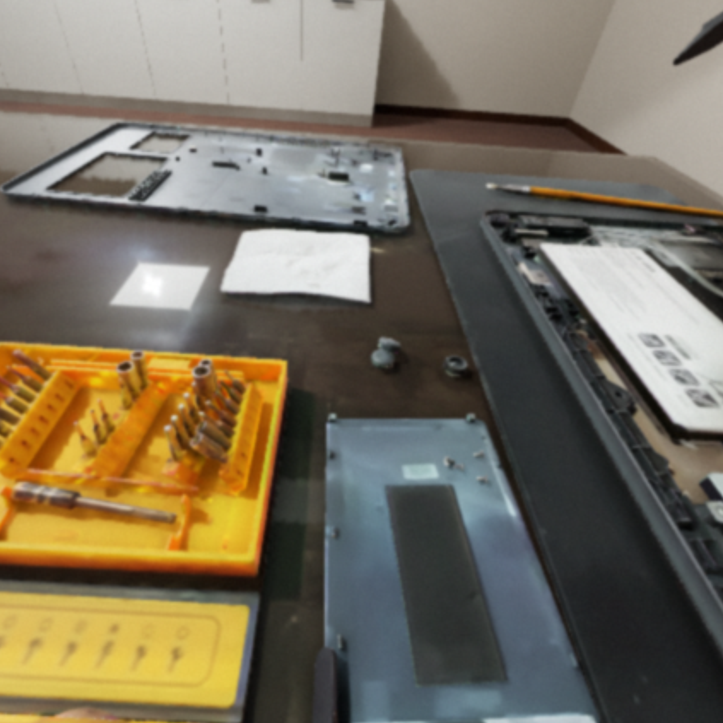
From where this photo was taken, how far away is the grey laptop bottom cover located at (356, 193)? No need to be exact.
I'd say 0.42 meters.
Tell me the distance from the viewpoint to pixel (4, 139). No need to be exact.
Around 0.46 meters.
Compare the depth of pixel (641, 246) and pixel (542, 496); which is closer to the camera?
Pretty sure it's pixel (542, 496).
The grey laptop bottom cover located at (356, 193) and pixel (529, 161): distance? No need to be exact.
It's about 0.29 meters.
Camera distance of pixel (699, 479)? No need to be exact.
The depth is 0.19 meters.
